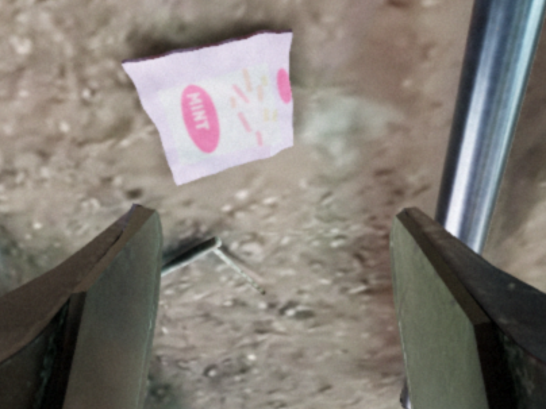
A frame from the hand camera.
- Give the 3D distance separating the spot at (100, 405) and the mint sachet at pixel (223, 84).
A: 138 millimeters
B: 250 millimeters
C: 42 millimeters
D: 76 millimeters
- A
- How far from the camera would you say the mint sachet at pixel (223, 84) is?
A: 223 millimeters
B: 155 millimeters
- A
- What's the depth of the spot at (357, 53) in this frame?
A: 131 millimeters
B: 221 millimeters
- B
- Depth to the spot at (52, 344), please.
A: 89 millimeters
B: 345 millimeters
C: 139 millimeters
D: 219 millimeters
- A
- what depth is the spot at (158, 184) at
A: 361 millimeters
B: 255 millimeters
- B
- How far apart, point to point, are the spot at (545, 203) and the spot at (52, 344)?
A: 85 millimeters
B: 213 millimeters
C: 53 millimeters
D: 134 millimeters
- B
